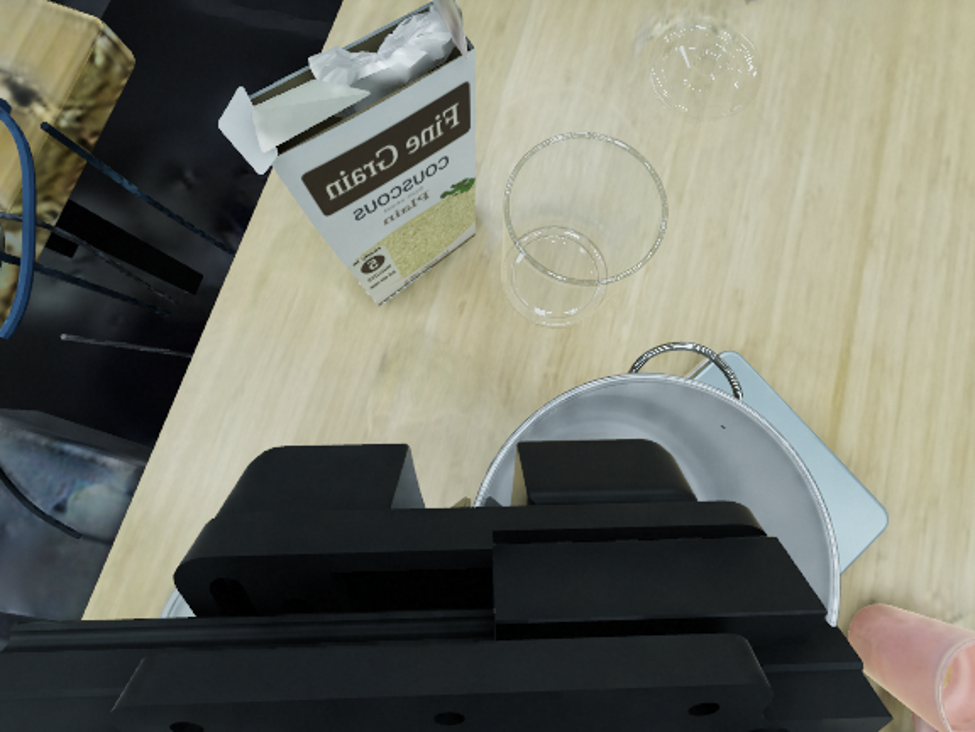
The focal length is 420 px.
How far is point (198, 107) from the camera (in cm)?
121.3
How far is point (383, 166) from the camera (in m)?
0.192
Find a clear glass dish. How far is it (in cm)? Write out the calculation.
Position in the image: (683, 65)
Edge pixels: (648, 71), (761, 71)
Span in the image = 761 - 648 = 113 px
Physical span ≈ 8.8 cm
Depth = focal length × physical span / span in the image = 420 × 8.8 / 113 = 32.7 cm
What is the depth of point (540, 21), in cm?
35.7
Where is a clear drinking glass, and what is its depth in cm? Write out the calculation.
Position in the image: (579, 185)
Edge pixels: (504, 290), (640, 154)
Span in the image = √((640 - 504)² + (290 - 154)²) = 192 px
Physical span ≈ 11.3 cm
Depth = focal length × physical span / span in the image = 420 × 11.3 / 192 = 24.7 cm
